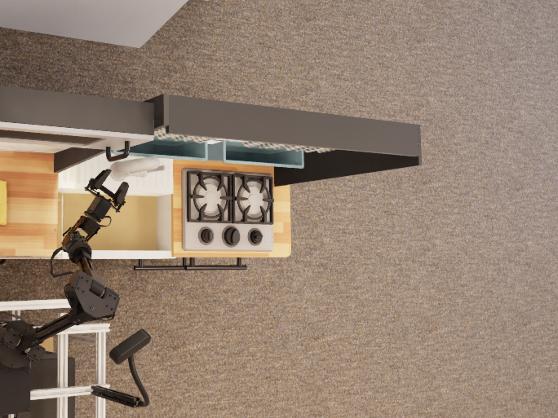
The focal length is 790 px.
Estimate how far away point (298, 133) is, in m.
1.595
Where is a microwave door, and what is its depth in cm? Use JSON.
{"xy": [112, 138], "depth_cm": 143.4}
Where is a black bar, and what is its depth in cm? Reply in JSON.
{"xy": [186, 267], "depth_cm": 210.3}
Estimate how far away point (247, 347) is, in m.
2.745
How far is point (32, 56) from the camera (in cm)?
244.3
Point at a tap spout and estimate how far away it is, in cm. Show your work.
Position in the image: (122, 165)
Opposite edges: (114, 169), (159, 161)
Size in the image = √((159 − 114)² + (169 − 161)²) = 46 px
True size ≈ 10.2 cm
Depth = focal length × true size / size in the image = 790 × 10.2 / 46 = 175.2 cm
